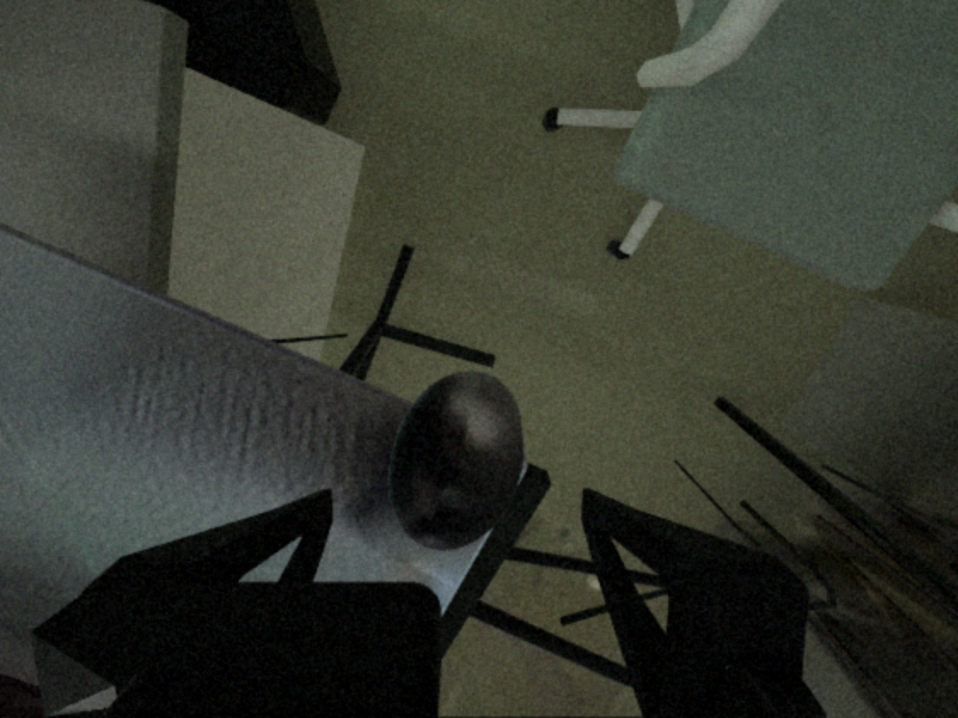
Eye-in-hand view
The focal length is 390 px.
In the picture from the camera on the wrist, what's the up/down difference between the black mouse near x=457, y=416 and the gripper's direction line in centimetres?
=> up 2.7
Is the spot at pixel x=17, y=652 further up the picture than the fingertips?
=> no
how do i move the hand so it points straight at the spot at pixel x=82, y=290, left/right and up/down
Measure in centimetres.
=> left 18.6, then up 8.1
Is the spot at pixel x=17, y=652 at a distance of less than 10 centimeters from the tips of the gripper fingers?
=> no
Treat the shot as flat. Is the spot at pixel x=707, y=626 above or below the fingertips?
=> below
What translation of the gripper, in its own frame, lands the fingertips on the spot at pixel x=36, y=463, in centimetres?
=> left 23.2, then down 1.4, then forward 5.6
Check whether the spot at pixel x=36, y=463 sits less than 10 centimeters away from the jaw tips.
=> no
